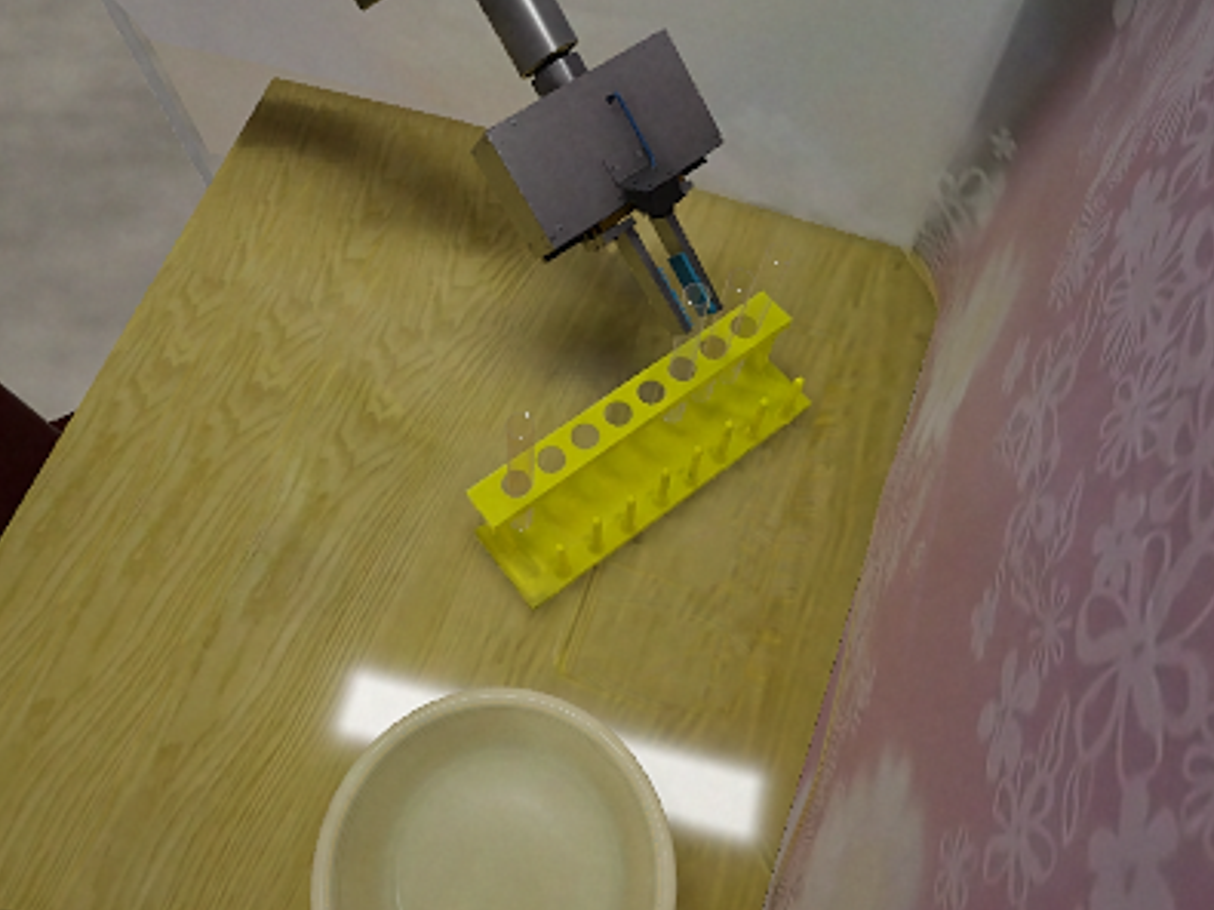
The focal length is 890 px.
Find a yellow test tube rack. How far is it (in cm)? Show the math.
Position in the image: (588, 521)
Opposite edges: (492, 556), (771, 352)
Span in the image = √((771 - 492)² + (556 - 352)²) = 346 px
Actual span ≈ 28.8 cm
Depth = focal length · actual span / span in the image = 890 · 28.8 / 346 = 74.1 cm
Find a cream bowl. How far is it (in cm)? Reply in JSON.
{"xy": [520, 890], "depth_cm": 62.0}
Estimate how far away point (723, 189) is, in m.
0.859
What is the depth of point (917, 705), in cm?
48.6
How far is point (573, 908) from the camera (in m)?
0.615
